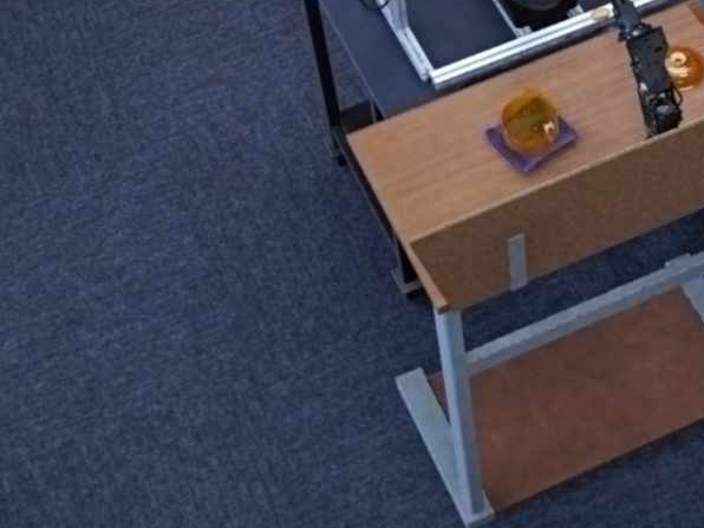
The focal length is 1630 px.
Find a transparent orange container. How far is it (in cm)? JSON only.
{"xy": [534, 111], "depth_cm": 241.4}
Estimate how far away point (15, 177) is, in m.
3.34
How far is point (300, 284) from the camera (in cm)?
312.4
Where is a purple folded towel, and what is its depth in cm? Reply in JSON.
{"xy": [525, 161], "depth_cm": 236.6}
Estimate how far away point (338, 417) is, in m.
2.94
